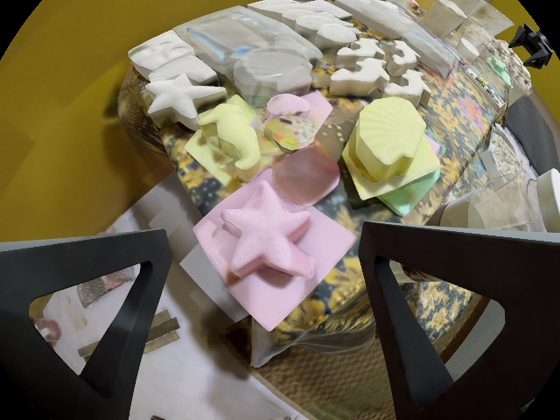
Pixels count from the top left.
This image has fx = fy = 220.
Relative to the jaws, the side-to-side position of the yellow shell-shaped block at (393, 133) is 7.9 centimetres right.
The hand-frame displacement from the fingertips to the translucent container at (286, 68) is 1.2 centimetres right, 9.2 centimetres up and 11.8 centimetres forward.
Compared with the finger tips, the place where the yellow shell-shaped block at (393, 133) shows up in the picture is higher.
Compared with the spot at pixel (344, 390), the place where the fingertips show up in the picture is higher.
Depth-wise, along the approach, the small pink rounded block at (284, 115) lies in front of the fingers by 10.0 centimetres.
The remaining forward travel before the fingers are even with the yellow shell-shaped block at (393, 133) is 6.3 centimetres.
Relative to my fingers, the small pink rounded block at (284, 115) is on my right.
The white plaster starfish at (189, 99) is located 14.4 centimetres from the end effector's fingertips.
